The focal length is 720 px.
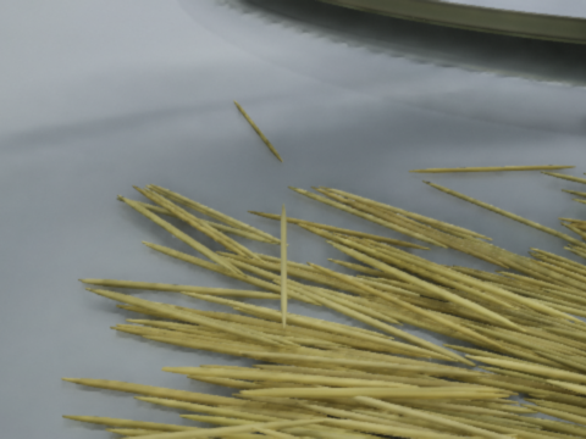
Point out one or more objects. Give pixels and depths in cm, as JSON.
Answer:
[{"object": "toothpick", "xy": [244, 429], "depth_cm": 15.7}]

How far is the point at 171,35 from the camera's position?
393 millimetres

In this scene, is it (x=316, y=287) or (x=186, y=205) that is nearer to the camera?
(x=316, y=287)

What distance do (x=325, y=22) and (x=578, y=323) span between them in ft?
0.869

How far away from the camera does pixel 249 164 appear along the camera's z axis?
27.1 centimetres

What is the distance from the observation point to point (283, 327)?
0.188 metres

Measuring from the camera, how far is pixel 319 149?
0.923 ft

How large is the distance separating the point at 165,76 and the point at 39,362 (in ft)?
0.635

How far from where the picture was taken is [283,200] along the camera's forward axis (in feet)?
0.817

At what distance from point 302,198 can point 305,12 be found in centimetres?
21.1

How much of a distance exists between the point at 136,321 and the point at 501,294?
9.9cm

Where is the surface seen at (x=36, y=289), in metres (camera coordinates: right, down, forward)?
(-0.075, 0.020, 0.207)

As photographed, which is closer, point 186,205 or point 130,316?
point 130,316

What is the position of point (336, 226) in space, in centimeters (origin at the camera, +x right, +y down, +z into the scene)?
(1.4, 0.2, 23.6)

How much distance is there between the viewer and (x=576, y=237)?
0.761 ft

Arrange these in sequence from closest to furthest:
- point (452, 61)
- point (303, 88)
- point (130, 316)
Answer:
point (130, 316) < point (303, 88) < point (452, 61)

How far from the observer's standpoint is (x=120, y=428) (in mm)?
163

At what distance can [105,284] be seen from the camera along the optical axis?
0.677ft
